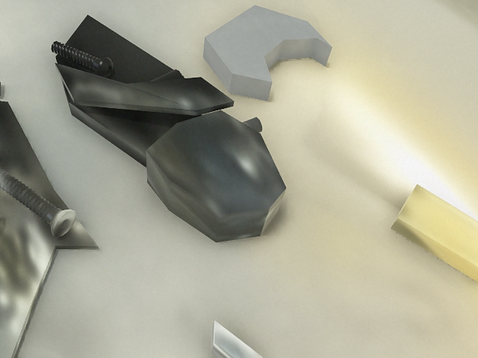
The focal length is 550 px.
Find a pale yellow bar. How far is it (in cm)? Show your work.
Location: (432, 221)
Edges: (433, 254), (460, 210)
Size in pixels = sqrt((460 - 433)**2 + (254 - 210)**2) = 52 px
True size ~ 2.0 cm
Distance from the camera = focal length * true size / size in pixels = 550 * 2.0 / 52 = 21.2 cm
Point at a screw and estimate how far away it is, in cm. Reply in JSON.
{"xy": [58, 215], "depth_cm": 17.7}
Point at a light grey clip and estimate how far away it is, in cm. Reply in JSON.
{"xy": [246, 62], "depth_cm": 22.4}
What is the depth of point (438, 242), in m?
0.194
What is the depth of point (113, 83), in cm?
20.3
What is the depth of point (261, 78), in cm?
22.0
